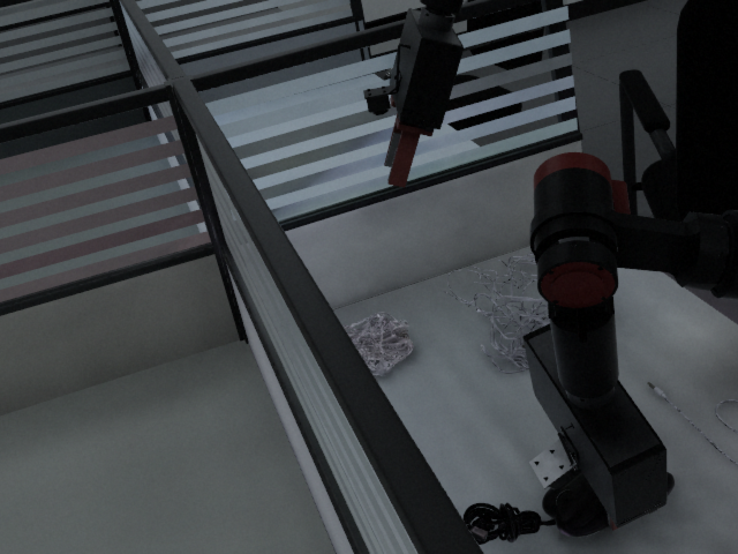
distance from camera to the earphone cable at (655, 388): 39.0 inches
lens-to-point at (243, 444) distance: 41.1 inches
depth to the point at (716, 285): 25.2 inches
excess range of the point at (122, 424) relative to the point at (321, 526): 8.6 inches
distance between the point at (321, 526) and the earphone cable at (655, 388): 14.9 inches
